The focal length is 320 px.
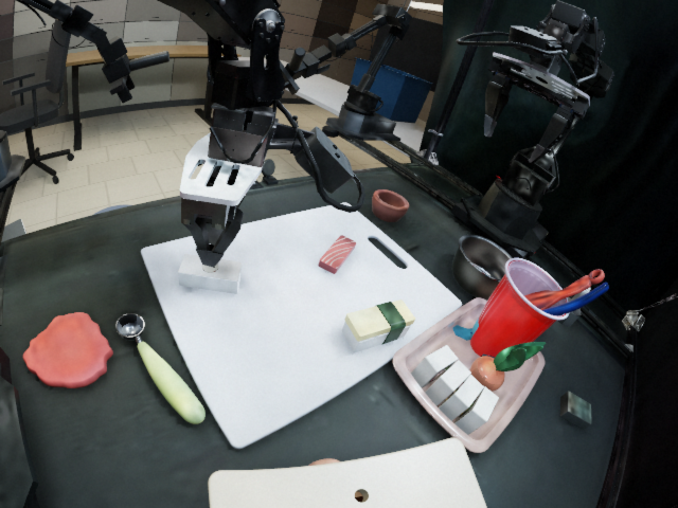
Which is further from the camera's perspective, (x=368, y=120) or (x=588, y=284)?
(x=368, y=120)

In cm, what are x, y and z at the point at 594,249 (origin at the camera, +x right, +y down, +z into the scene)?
(62.3, -1.2, 60.7)

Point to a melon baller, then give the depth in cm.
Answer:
(177, 392), 22.9 cm

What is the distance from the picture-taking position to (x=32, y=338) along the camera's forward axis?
0.711 ft

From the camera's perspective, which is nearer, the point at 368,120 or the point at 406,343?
the point at 406,343

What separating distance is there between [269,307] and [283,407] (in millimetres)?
119

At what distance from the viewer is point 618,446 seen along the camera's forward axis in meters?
0.279

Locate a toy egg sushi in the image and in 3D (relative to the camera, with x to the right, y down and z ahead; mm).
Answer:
(361, 331), at (23, 78, 312)

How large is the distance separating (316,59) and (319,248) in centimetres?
48.9

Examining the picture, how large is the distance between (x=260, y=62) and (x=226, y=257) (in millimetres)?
252

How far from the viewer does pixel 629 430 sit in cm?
28.9

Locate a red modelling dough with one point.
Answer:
(55,362)

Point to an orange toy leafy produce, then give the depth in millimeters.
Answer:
(518, 352), 283 millimeters

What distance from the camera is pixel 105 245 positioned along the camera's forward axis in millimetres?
347

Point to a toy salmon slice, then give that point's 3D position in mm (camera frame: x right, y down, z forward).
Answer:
[336,252], at (-4, -2, 434)

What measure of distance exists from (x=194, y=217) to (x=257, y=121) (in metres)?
0.088

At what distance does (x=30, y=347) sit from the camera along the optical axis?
0.660ft

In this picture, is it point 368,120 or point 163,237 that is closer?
point 163,237

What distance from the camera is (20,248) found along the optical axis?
0.286 meters

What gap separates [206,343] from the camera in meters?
0.287

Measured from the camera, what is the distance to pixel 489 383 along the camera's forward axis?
0.304 metres

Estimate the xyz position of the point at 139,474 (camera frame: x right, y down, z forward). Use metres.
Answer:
(-0.159, 0.176, 0.177)

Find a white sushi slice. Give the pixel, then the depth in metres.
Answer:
(446, 386), 0.284 metres
